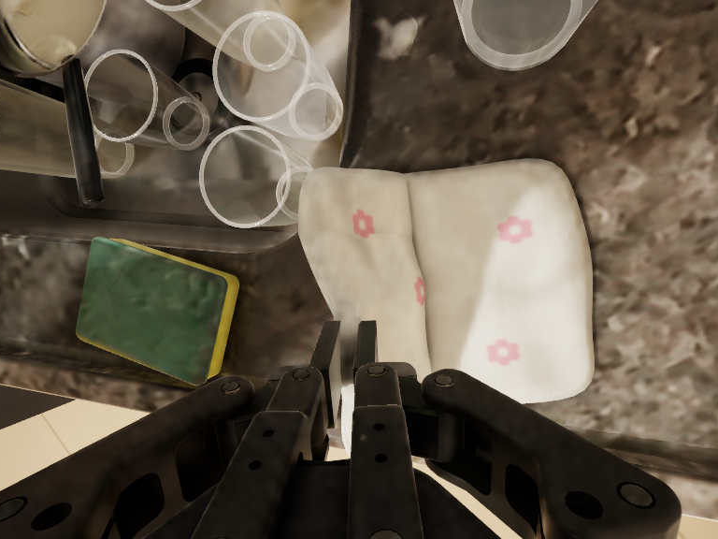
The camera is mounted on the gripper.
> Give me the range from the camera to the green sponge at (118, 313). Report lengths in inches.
11.9
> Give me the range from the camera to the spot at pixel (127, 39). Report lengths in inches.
15.7
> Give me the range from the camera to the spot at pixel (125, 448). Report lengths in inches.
3.7
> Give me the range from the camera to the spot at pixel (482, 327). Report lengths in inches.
9.8
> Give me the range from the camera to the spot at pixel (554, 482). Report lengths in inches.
3.0
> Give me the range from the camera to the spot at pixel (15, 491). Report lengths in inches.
3.3
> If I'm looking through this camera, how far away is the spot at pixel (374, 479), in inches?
2.9
